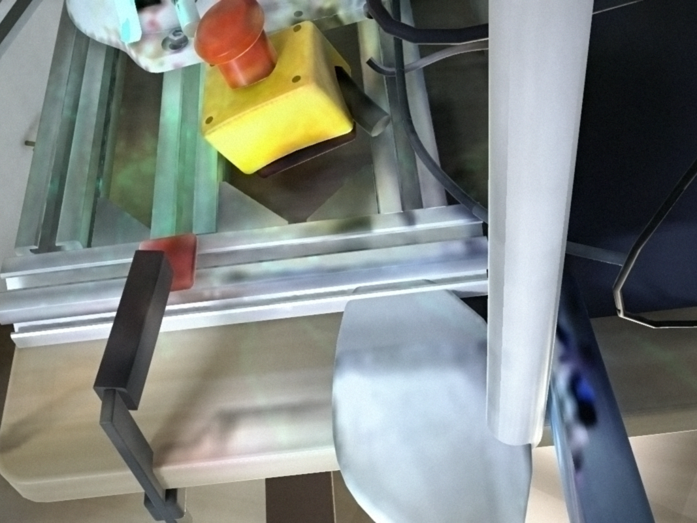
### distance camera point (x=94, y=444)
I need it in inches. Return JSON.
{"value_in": 18.4}

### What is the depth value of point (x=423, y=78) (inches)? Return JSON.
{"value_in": 21.9}

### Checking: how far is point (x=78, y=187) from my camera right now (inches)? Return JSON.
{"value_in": 20.4}

